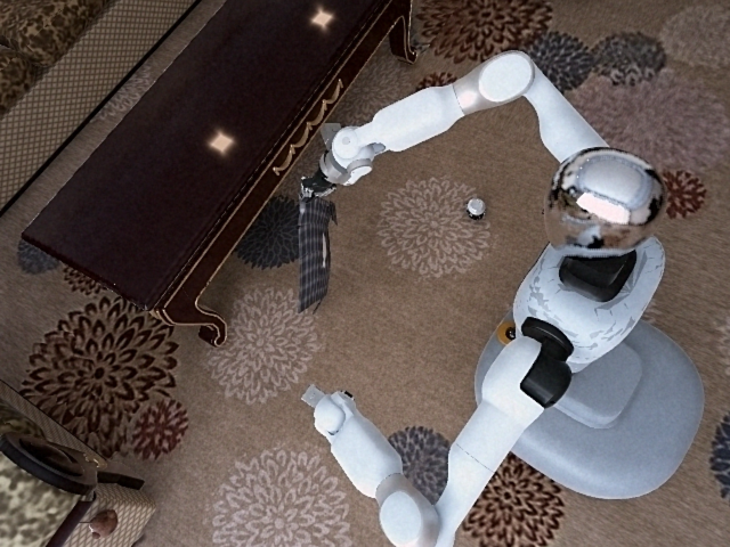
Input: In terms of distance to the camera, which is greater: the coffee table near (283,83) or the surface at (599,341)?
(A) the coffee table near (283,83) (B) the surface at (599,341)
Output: (A)
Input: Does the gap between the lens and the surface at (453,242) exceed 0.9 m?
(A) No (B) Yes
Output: (B)
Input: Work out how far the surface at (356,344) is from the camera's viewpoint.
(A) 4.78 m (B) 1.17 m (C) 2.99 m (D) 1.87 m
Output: (D)
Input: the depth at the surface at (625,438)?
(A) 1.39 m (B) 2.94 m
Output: (A)
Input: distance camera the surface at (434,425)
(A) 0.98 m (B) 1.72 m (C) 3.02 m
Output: (B)
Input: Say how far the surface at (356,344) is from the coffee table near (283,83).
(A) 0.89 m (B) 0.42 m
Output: (A)
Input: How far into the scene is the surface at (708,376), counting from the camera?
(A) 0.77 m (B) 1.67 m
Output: (B)
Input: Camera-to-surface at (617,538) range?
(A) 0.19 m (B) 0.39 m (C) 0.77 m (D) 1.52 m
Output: (D)
